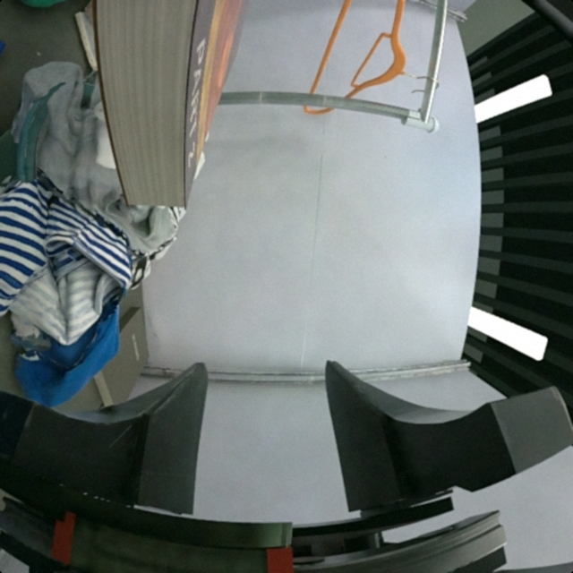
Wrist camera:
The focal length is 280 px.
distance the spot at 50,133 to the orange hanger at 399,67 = 19.1 inches
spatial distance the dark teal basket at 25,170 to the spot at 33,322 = 5.4 inches
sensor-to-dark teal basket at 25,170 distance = 5.0 inches
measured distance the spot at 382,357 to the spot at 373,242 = 12.4 inches
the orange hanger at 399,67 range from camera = 13.0 inches
